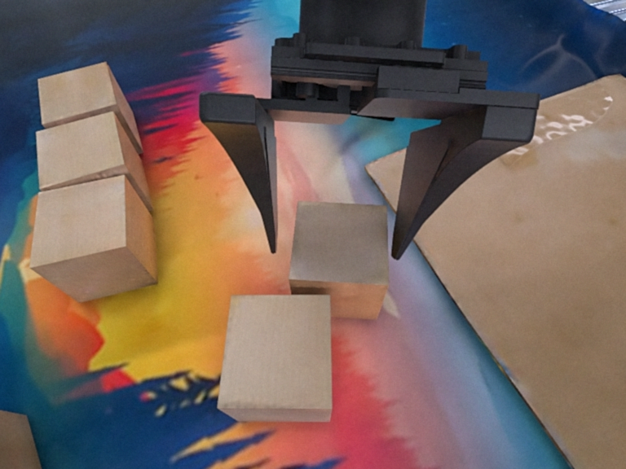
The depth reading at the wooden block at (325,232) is 24.4 centimetres.
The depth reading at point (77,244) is 24.5 centimetres.
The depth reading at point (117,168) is 28.0 centimetres.
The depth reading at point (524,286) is 27.7 centimetres.
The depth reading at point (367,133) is 37.1 centimetres.
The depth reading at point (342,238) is 24.2 centimetres.
